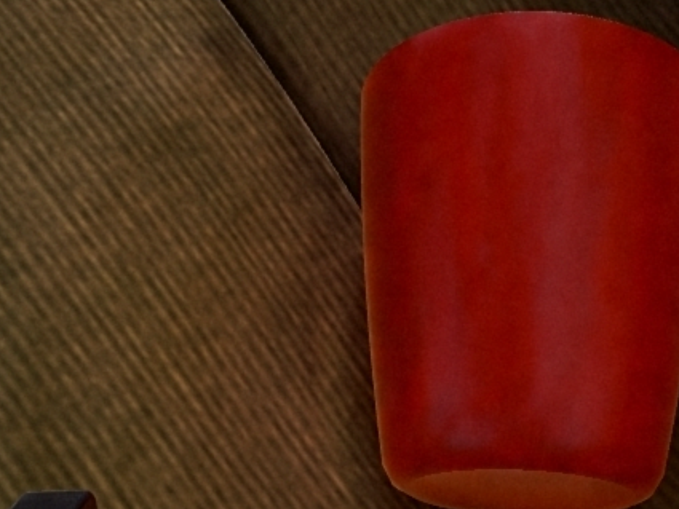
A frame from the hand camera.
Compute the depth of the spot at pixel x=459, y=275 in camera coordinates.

8.5 inches.

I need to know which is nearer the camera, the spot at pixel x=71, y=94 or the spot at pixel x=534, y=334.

The spot at pixel x=534, y=334.

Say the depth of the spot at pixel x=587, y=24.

8.9 inches.

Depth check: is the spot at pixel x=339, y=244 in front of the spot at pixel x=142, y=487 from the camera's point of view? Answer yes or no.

No.

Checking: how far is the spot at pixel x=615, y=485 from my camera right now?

8.6 inches.

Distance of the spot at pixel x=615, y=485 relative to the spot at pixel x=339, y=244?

3.6 inches.

